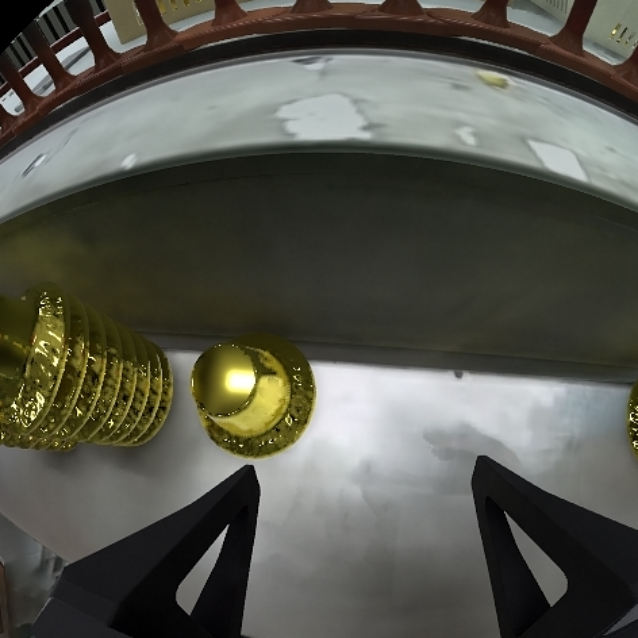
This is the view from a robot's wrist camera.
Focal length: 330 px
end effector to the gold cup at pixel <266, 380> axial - 0.100 m.
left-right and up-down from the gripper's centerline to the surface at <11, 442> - Left by 0.314 m and down by 0.052 m.
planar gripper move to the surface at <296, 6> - Left by 0.036 m and up by 0.218 m.
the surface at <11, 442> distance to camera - 0.162 m.
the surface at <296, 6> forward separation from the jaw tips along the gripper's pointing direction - 0.091 m.
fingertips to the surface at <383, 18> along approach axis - 0.085 m.
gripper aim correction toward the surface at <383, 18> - Right by 0.011 m and up by 0.201 m.
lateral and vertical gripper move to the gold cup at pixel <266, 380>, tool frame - Left by 0.061 m and down by 0.015 m.
